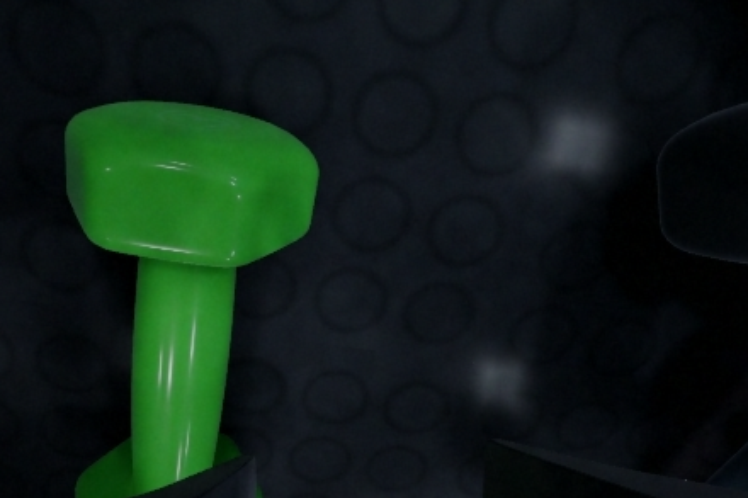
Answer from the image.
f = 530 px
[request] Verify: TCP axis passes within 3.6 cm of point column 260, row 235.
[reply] No.
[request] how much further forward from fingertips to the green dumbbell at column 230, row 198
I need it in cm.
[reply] 2.5 cm.
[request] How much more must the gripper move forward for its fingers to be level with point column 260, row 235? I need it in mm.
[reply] 33 mm from the fingertips.
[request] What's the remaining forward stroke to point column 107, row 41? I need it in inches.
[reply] Something like 2.8 in.
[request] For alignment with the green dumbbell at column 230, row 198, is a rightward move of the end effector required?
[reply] No.
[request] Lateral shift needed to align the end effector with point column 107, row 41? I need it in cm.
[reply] Maybe 7.4 cm left.
